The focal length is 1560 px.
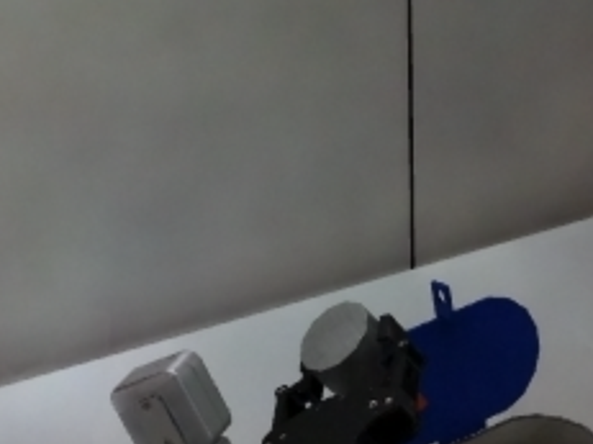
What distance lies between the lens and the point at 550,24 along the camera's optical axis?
4.636ft

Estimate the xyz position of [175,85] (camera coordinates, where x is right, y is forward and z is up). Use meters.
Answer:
(-0.100, 1.284, 0.112)

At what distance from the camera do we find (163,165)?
131.6cm

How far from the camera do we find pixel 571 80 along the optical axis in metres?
1.454

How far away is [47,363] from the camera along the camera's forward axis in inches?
53.71

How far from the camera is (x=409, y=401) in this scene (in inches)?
32.80

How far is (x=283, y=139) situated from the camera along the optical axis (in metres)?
1.354

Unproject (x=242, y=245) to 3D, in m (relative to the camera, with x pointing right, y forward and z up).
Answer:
(-0.048, 1.390, -0.020)

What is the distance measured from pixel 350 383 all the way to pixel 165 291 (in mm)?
528

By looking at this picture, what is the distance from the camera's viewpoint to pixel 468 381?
1.080m

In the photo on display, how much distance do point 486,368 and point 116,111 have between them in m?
0.385

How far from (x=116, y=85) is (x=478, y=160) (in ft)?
1.222

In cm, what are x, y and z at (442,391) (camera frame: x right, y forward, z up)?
(9.9, 107.1, -11.4)

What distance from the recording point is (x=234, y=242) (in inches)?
54.53

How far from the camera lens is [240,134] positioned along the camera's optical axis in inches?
52.48
